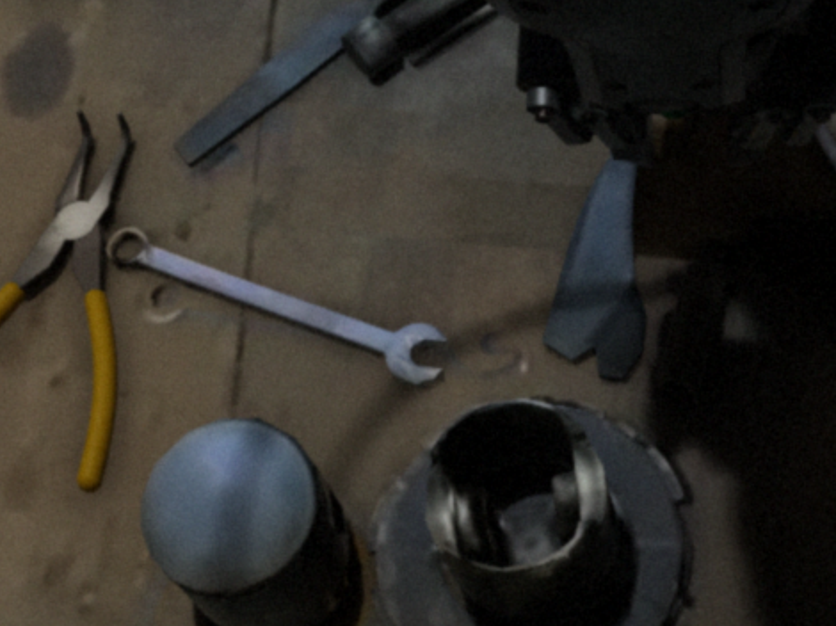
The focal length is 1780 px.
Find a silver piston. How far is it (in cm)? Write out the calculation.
Position in the image: (221, 514)
Endpoints: (174, 446), (329, 613)
Size in pixels = √((329 − 174)² + (613 − 446)²) = 228 px
True size ≈ 7.9 cm
Depth = focal length × true size / size in pixels = 1780 × 7.9 / 228 = 61.7 cm
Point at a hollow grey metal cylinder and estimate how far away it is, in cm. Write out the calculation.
Position in the image: (554, 530)
Endpoints: (479, 407), (565, 622)
Size in pixels = √((565 − 479)² + (622 − 407)²) = 232 px
True size ≈ 7.7 cm
Depth = focal length × true size / size in pixels = 1780 × 7.7 / 232 = 59.1 cm
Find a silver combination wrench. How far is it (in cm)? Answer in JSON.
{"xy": [402, 354], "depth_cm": 64.9}
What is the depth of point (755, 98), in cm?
50.2
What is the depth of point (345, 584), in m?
0.608
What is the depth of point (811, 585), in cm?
58.5
